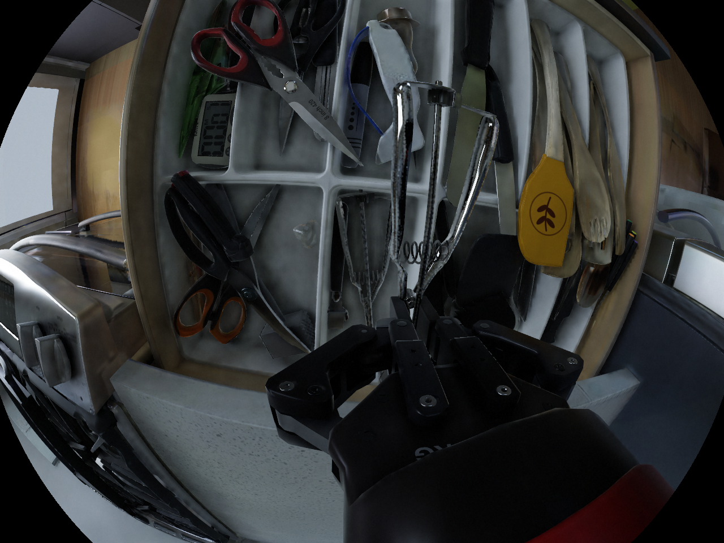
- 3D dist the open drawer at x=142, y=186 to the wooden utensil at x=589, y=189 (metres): 0.469
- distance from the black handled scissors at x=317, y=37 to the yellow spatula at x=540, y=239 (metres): 0.297
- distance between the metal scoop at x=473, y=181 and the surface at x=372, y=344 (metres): 0.105
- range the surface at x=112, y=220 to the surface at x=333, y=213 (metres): 1.078
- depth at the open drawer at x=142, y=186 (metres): 0.192
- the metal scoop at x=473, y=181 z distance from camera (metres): 0.136
